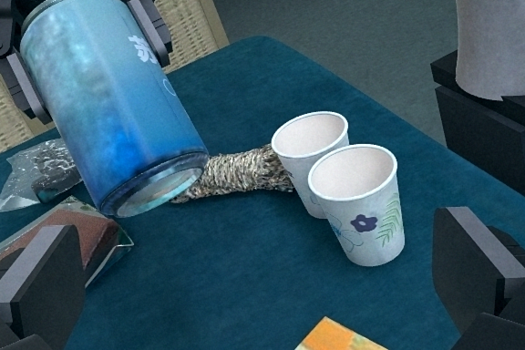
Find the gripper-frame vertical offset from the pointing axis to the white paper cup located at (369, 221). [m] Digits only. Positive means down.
0.124
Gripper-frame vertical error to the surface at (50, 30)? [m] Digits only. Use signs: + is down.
-0.036
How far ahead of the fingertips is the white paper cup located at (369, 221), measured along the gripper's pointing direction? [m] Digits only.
0.295
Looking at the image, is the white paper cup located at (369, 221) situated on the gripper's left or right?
right
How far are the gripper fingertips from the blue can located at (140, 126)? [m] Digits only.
0.158
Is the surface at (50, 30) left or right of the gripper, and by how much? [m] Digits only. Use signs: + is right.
-0.103
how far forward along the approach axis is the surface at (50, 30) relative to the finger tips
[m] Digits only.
0.175
